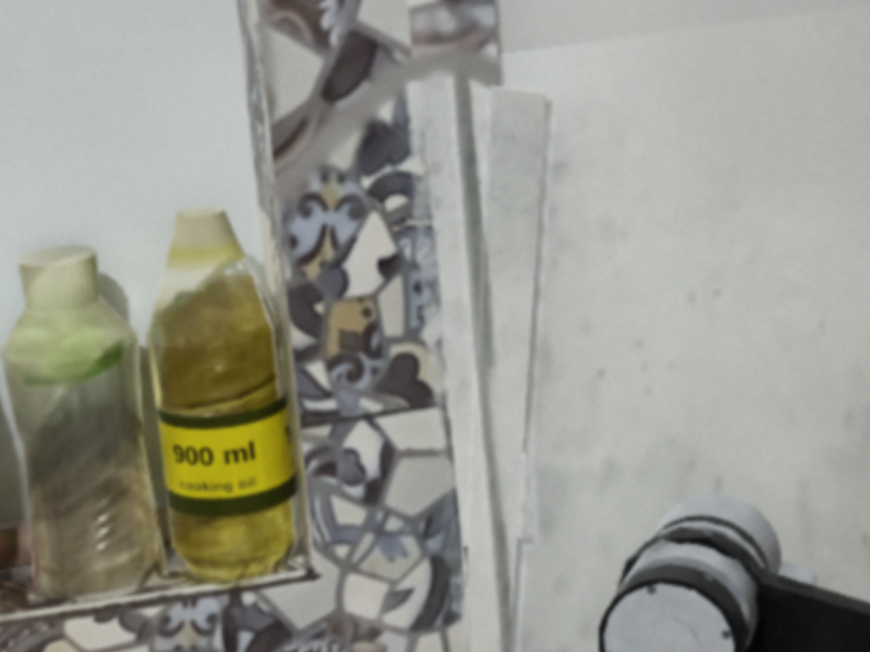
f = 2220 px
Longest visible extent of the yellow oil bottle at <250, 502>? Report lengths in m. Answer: 0.22
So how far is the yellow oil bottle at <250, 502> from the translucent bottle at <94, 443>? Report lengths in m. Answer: 0.11
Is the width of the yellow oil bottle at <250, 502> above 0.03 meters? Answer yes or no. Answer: Yes
